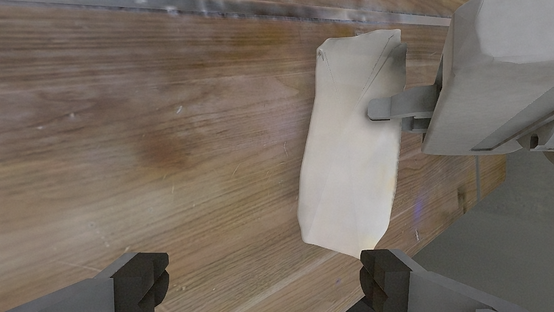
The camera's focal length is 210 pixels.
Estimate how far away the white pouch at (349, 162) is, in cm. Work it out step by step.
Physical size ≈ 21.4 cm
Opposite edges: (341, 252), (362, 34)
Size in pixels = sqrt((362 - 341)^2 + (252 - 34)^2) = 219 px
Depth = focal length * physical size / size in pixels = 210 * 21.4 / 219 = 20.5 cm
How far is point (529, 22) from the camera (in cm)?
7.9
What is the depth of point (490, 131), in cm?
15.4
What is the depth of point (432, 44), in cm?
43.7
